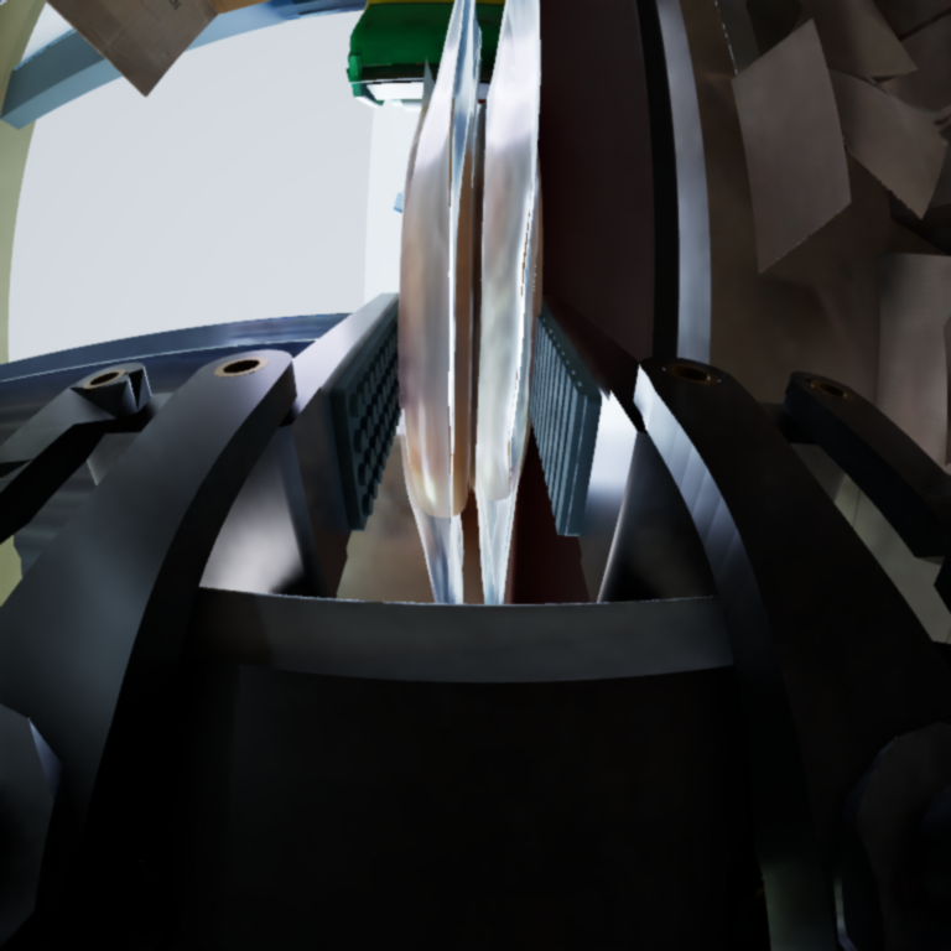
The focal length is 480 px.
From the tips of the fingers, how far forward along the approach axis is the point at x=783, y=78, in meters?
0.244 meters.

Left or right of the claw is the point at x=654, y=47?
Right.

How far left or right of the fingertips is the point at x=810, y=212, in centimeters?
24.4 centimeters to the right.

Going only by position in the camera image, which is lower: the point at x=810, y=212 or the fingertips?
The fingertips.

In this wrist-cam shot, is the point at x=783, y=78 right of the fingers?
Yes.

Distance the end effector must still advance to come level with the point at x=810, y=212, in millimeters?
202 millimeters.

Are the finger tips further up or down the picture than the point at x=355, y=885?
Up.

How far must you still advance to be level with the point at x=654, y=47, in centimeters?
10.2 centimeters.

